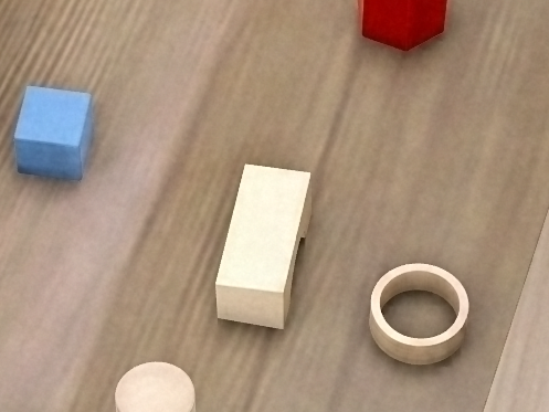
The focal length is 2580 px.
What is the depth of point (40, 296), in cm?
107.9
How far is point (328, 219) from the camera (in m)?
1.10
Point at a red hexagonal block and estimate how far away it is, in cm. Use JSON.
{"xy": [400, 1], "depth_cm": 113.2}
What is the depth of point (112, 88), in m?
1.15
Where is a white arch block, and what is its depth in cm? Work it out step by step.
Location: (252, 259)
Opposite edges: (245, 322), (282, 169)
Span in pixels = sqrt((282 - 245)^2 + (322 - 169)^2) = 157 px
Real span ≈ 6.7 cm
Distance from the camera = focal length * real span / span in pixels = 2580 * 6.7 / 157 = 110.1 cm
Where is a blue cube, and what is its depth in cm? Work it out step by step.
Location: (49, 137)
Opposite edges: (48, 176), (59, 89)
Span in pixels = sqrt((59 - 48)^2 + (176 - 89)^2) = 88 px
Real span ≈ 3.8 cm
Distance from the camera = focal length * real span / span in pixels = 2580 * 3.8 / 88 = 111.4 cm
